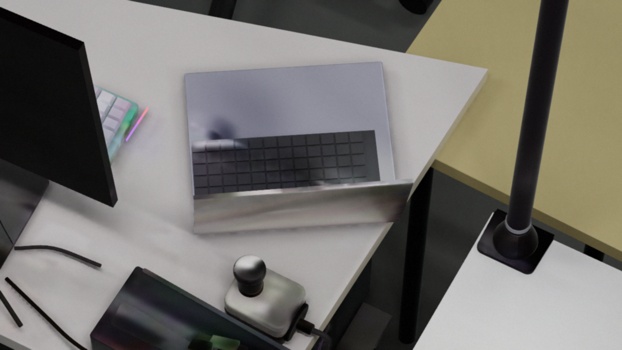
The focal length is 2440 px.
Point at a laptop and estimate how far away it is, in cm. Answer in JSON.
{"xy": [297, 176], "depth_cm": 299.5}
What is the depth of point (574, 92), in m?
3.124
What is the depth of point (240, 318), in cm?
289.0
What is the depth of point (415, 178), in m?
3.024
